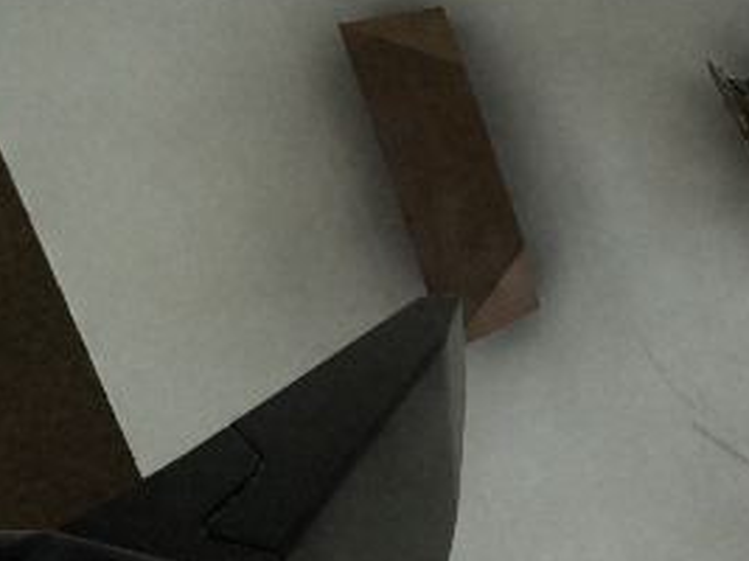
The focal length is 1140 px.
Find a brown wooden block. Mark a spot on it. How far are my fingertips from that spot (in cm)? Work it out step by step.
Where the fingertips would meet: pixel (679, 344), depth ≈ 11.1 cm
Brown wooden block: pixel (453, 169), depth ≈ 20.8 cm
Ahead = object depth - fingertip depth = 20.8 - 11.1 = 9.7 cm
Right of the fingertips ≈ -2.7 cm
Down from the fingertips ≈ -1.6 cm
Straight-line distance = √(ahead² + right² + down²) = √(9.7² + (-2.7)² + (-1.6)²) = 10.2 cm
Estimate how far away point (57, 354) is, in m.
1.28
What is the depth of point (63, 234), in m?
0.23
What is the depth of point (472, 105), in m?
0.21
